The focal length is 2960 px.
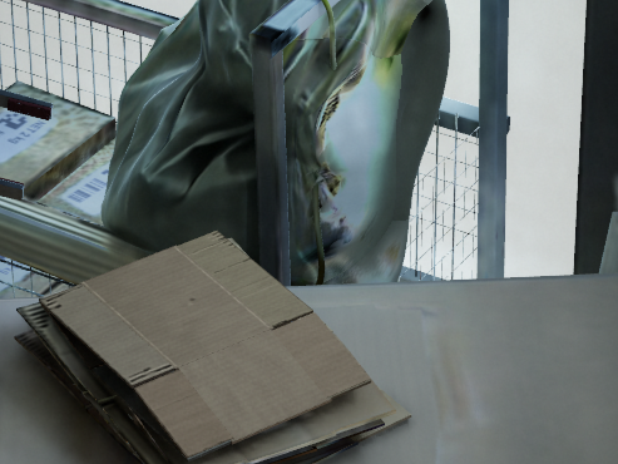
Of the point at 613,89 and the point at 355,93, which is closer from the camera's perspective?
the point at 355,93

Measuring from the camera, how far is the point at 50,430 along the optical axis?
8.844ft

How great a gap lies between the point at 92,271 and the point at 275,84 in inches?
15.13

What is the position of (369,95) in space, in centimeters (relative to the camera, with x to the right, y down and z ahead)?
(6.1, -13.8, 301.0)

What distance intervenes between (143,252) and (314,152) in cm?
29.5

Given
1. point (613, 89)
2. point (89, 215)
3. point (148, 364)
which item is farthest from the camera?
point (89, 215)

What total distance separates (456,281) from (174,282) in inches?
12.83

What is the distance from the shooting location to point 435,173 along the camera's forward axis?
138.55 inches

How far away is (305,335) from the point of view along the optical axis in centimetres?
265.3

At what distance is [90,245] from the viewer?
3.193 metres

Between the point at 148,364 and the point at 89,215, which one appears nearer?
the point at 148,364

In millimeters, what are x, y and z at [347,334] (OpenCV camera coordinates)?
(37, 98, 2824)

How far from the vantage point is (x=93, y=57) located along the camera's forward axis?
3751 mm

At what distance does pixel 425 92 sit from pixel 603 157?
0.976ft

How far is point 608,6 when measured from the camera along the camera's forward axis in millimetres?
3275

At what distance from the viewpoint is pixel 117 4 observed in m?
3.690

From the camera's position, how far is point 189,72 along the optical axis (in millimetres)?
3181
